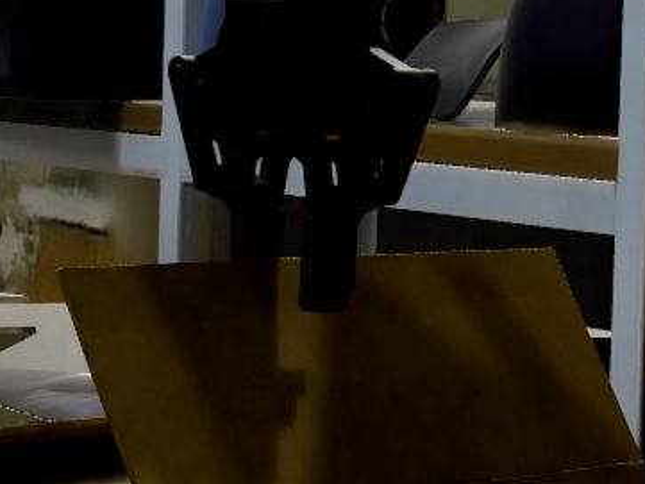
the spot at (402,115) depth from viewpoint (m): 1.16
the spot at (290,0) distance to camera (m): 1.17
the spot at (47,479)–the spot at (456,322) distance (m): 0.19
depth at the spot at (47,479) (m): 1.23
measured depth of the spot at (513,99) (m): 1.46
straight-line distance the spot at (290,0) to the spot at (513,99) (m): 0.31
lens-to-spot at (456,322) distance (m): 1.28
